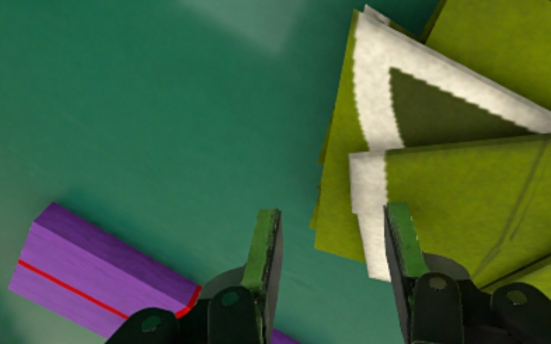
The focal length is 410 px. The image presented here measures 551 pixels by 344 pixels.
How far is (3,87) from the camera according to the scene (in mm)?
275

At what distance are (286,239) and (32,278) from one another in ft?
0.998

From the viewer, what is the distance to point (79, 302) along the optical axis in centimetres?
48.0

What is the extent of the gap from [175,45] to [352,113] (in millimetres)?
98

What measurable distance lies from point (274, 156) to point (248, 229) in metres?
0.084

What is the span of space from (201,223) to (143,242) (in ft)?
0.261

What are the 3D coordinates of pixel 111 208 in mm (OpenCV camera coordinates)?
(-120, 24, 347)

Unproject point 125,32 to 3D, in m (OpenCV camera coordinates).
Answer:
(-0.069, -0.068, 0.203)

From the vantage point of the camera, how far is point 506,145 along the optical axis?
0.127m

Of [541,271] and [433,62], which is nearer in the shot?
[433,62]

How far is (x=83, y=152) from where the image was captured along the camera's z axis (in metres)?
0.299

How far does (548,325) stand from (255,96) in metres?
0.151

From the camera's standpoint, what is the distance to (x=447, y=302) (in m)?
0.103

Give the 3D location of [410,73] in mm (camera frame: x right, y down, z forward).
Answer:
(46, -33, 130)

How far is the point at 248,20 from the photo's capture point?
6.74 inches

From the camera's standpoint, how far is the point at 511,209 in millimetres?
142

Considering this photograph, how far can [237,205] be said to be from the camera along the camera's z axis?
0.925 ft

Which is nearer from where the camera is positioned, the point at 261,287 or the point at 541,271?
the point at 261,287

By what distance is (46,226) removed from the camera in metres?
0.362

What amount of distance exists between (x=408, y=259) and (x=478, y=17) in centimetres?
7.7
